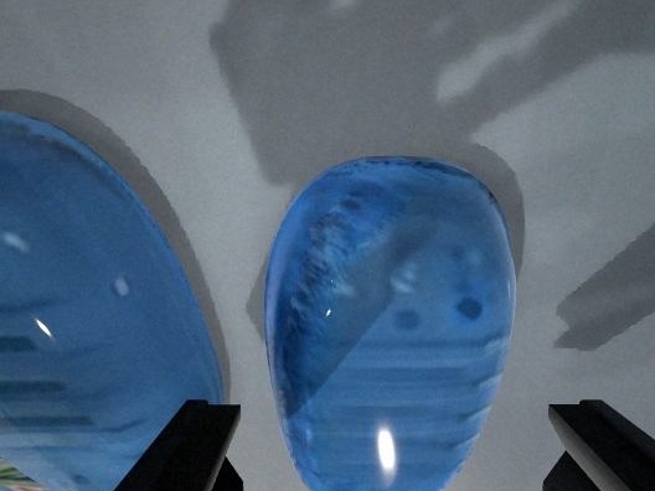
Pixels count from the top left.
Query: Can you tell how much farther the camera is from pixel 421,481 than from the blue soap dish at 378,357 (centimeters)? Digits only.
Result: 2.5
Query: Camera distance of pixel 414,451 (centimeters)? Digits only.
Result: 7.3
Query: i need the depth for pixel 392,253
I need it in centimeters. Digits only.
Result: 4.6
Query: 4 cm — is pixel 273,352 closer than that to the camera? True or false?
Result: False
Query: What's the depth to pixel 438,435 (centimeters)? Digits only.
Result: 6.9
